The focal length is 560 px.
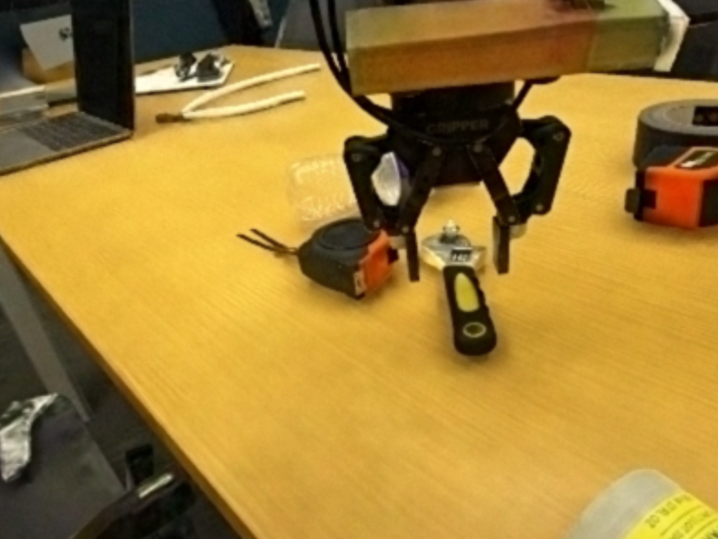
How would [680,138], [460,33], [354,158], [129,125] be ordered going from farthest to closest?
1. [129,125]
2. [680,138]
3. [354,158]
4. [460,33]

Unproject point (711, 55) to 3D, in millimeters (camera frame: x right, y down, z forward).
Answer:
(566, -341, 891)

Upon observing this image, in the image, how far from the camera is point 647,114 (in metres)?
0.59

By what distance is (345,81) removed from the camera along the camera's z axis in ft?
1.08

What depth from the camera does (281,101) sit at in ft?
3.42

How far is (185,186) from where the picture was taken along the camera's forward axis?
72.5 centimetres

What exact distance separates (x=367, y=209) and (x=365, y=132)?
49.3 centimetres

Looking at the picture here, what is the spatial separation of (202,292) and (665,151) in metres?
0.43

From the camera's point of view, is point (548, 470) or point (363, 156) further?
point (363, 156)

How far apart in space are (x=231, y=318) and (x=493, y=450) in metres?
0.23

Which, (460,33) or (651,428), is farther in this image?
(651,428)

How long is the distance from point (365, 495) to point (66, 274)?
1.324ft

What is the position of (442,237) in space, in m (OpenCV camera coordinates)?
(0.073, -0.027, 0.488)

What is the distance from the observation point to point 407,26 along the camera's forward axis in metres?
0.24

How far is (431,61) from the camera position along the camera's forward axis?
23.8 centimetres

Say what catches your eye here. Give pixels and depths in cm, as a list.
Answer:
- laptop (99,33): 102.0 cm
- adjustable wrench (471,318): 36.3 cm

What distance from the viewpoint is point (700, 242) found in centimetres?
44.6

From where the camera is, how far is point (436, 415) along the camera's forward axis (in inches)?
12.58
